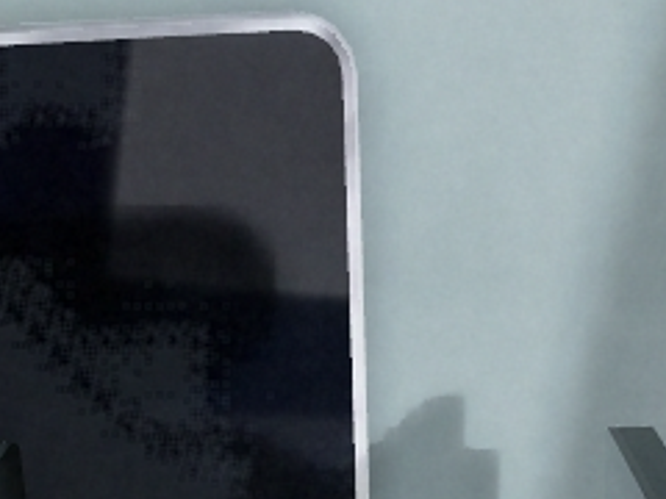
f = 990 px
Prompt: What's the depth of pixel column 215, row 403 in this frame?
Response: Approximately 19.4 cm

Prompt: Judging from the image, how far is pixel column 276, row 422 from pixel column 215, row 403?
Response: Approximately 1.3 cm

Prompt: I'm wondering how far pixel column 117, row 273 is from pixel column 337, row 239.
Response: Approximately 4.1 cm

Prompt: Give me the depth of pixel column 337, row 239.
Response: Approximately 18.4 cm

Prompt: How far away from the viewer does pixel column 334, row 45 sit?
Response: Approximately 17.2 cm

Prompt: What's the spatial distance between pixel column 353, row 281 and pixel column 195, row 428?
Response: Approximately 4.2 cm

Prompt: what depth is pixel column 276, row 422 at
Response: Approximately 19.7 cm

